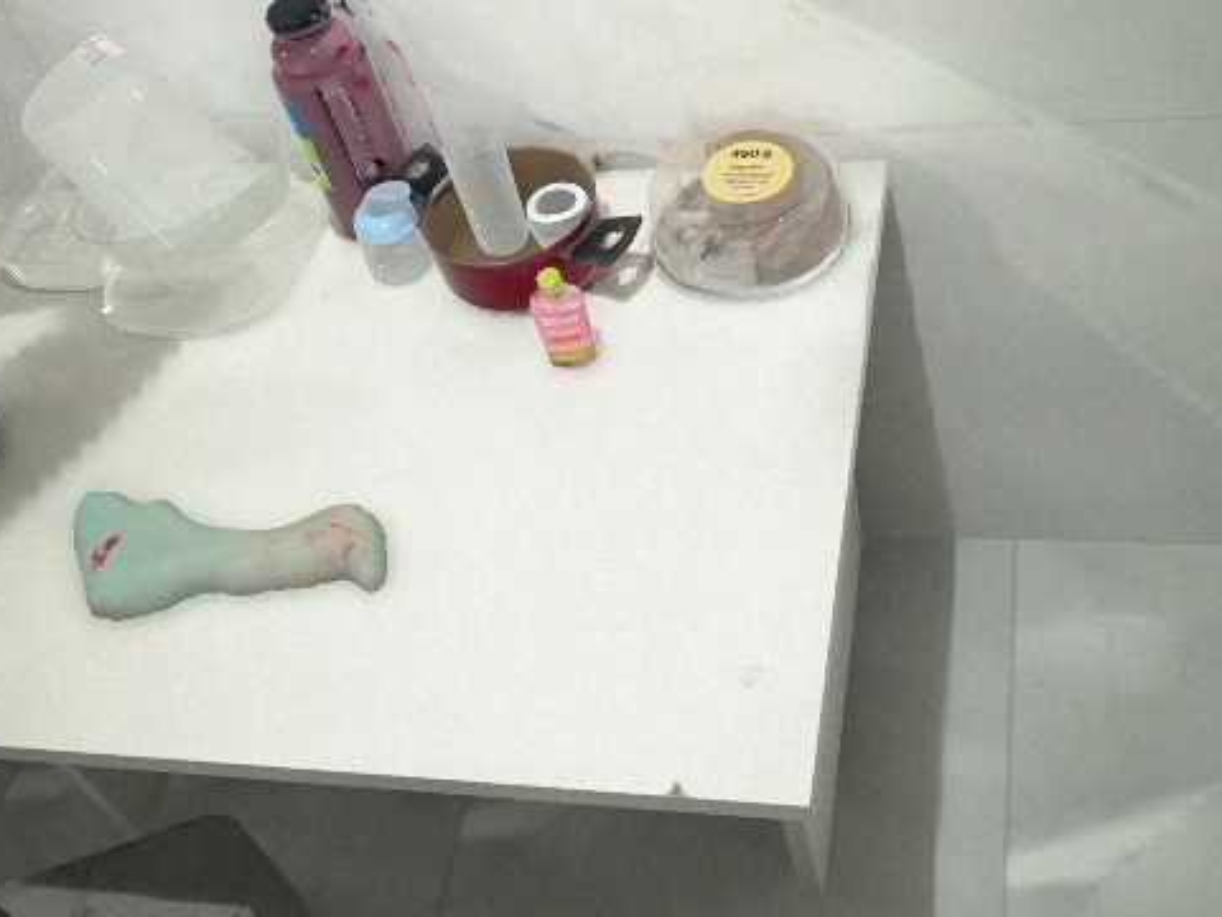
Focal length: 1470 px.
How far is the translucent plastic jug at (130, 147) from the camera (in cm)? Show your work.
Real size ≈ 14.0 cm
Edge pixels: (84, 194), (181, 96)
Apparent size = √((181 - 84)² + (194 - 96)²) = 138 px
Distance = focal length × real size / apparent size = 1470 × 14.0 / 138 = 149.1 cm
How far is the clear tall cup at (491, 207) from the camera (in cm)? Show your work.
Real size ≈ 13.3 cm
Edge pixels: (465, 127), (507, 254)
Apparent size = √((507 - 465)² + (254 - 127)²) = 134 px
Distance = focal length × real size / apparent size = 1470 × 13.3 / 134 = 145.9 cm
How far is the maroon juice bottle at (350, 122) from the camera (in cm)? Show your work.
Real size ≈ 9.8 cm
Edge pixels: (300, 142), (390, 107)
Apparent size = √((390 - 300)² + (142 - 107)²) = 97 px
Distance = focal length × real size / apparent size = 1470 × 9.8 / 97 = 148.5 cm
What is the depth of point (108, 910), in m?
1.582
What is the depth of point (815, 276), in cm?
141.5
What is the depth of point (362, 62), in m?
1.457
